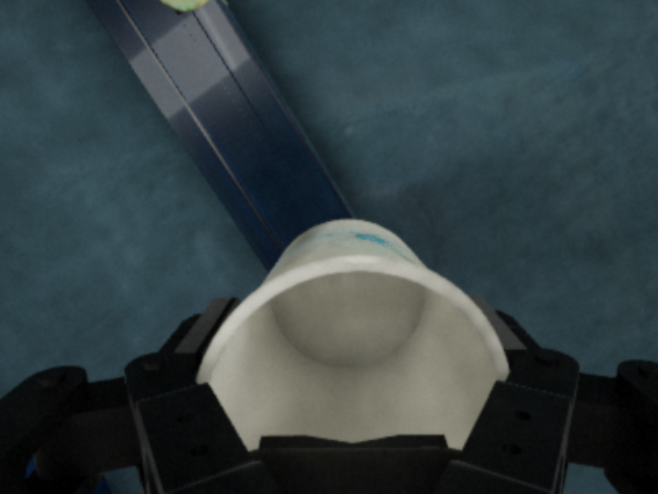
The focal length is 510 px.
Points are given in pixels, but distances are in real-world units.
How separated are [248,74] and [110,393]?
0.15 meters

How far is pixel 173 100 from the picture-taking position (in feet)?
0.73

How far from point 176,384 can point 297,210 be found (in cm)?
14.2

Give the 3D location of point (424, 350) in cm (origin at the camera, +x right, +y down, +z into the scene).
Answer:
(3.1, 3.4, 16.9)

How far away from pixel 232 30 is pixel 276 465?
187 millimetres

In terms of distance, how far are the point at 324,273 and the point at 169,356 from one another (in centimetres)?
4.0

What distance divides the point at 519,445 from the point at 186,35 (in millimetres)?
205

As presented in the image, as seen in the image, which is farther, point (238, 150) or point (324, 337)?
point (238, 150)

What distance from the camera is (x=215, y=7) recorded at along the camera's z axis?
21.2 centimetres

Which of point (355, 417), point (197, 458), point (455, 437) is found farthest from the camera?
point (355, 417)

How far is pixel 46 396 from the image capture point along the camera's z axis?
9.8cm

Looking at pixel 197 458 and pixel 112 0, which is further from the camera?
pixel 112 0

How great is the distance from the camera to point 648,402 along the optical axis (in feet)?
0.30

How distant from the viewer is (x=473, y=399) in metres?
0.12

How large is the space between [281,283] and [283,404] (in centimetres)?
7.0

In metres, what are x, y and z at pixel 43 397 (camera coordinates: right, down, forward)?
(-0.053, 0.028, 0.097)

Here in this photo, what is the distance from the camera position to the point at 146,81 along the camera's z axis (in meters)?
0.22

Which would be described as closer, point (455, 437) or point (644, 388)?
point (644, 388)

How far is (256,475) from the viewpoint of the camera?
0.213 ft

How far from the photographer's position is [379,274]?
177mm

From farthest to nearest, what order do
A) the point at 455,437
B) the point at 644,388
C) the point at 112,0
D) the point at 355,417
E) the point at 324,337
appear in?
the point at 112,0 > the point at 324,337 > the point at 355,417 > the point at 455,437 > the point at 644,388

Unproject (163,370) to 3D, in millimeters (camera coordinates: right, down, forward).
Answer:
(-34, 25, 106)

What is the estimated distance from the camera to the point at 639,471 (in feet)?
0.33
